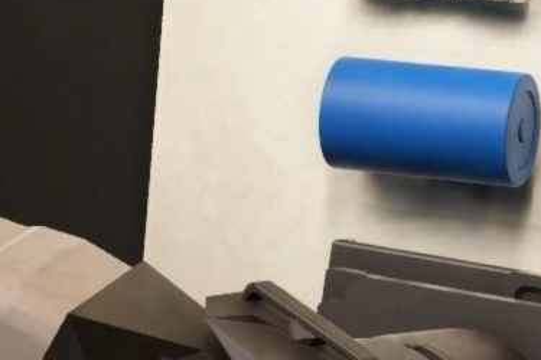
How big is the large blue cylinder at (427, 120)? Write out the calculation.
True size ≈ 6.5 cm
Edge pixels: (318, 110), (539, 131)
Apparent size = √((539 − 318)² + (131 − 110)²) = 222 px
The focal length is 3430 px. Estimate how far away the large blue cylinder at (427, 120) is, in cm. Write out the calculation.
Depth = focal length × true size ÷ apparent size = 3430 × 6.5 ÷ 222 = 100.4 cm
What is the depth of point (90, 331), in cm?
68.0
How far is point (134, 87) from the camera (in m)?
1.064
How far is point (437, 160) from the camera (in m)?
0.995
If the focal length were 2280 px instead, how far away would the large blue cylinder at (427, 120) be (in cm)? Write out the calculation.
Depth = focal length × true size ÷ apparent size = 2280 × 6.5 ÷ 222 = 66.8 cm
